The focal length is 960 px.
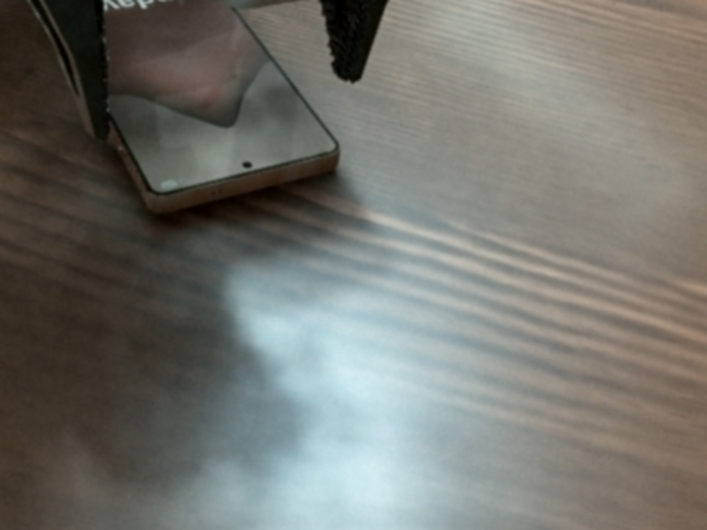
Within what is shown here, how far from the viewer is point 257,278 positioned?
330 millimetres

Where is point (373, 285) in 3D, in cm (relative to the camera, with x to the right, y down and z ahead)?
(0.7, 0.7, 33.4)

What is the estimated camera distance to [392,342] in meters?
0.317

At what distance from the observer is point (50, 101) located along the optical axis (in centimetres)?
38.3

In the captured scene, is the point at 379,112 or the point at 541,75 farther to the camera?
the point at 541,75

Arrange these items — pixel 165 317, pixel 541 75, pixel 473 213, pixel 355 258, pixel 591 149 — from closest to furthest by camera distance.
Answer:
pixel 165 317 < pixel 355 258 < pixel 473 213 < pixel 591 149 < pixel 541 75

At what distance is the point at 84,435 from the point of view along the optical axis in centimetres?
27.9

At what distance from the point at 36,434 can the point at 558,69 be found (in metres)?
0.284

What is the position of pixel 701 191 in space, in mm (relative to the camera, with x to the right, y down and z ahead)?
(141, -30, 392)

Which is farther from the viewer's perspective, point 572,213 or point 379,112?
point 379,112

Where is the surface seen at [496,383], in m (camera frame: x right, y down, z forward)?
(0.046, 0.038, 0.311)

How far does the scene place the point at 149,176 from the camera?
0.345 metres

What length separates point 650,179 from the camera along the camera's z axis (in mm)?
393

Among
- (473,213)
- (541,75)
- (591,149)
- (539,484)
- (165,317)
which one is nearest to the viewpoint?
(539,484)

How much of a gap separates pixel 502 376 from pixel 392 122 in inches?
5.24

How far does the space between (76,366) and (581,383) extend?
0.527ft

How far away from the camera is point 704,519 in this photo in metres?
0.285

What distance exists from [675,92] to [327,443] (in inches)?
10.00

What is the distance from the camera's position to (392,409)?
299mm

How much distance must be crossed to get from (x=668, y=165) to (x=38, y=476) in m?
0.275

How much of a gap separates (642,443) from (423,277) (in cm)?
9.1

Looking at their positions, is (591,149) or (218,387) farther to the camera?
(591,149)

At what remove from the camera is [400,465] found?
0.936 feet
